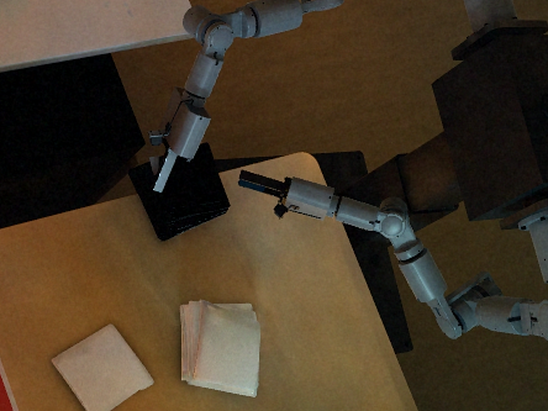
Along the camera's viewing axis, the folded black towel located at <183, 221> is 2.52 m out.
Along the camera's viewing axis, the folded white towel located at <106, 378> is 2.41 m out.
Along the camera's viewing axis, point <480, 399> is 3.77 m out.
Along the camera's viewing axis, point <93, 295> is 2.47 m out.
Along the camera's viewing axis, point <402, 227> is 2.59 m out.
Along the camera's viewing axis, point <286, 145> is 3.73 m out.
